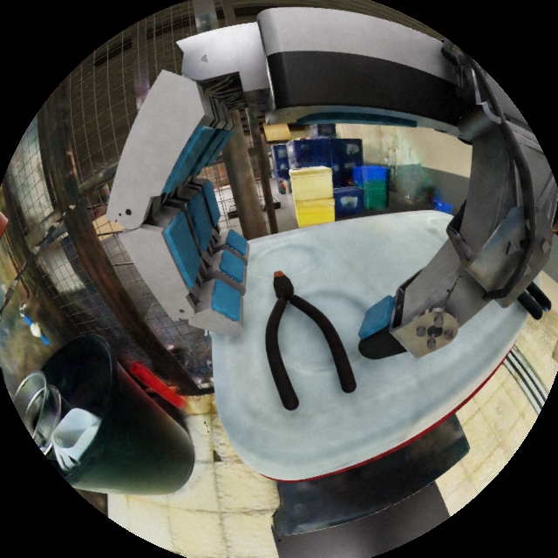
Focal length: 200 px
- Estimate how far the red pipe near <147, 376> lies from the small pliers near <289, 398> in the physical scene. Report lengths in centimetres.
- Approximately 97.9 cm
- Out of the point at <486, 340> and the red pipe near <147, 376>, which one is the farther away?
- The red pipe near <147, 376>
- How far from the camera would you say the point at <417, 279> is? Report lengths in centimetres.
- Approximately 7.7 cm
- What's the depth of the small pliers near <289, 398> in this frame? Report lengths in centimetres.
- Approximately 8.4 cm
